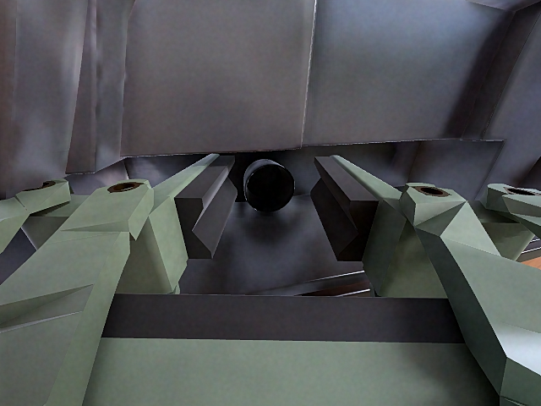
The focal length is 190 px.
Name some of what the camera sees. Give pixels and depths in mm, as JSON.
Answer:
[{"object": "small black cap", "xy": [272, 196], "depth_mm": 124}]

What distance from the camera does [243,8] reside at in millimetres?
56

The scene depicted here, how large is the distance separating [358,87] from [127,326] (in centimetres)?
10.0

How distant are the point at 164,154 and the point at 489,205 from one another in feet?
0.298

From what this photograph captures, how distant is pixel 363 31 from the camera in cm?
7.2

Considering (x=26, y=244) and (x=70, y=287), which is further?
(x=26, y=244)

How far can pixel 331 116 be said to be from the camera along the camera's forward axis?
8.3cm

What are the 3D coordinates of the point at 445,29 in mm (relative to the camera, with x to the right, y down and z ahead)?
(72, -71, 79)

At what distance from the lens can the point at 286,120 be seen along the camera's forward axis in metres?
0.072

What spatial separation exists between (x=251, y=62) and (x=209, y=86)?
0.052ft

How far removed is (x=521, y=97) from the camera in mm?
91

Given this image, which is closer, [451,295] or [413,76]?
[451,295]

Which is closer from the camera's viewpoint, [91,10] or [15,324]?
[15,324]

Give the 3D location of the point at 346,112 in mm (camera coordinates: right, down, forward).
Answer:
(33, -39, 83)

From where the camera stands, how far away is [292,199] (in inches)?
5.25

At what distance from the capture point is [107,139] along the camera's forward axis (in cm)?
5.4

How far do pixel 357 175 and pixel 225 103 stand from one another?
51 mm

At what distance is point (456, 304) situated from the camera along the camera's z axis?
0.021m
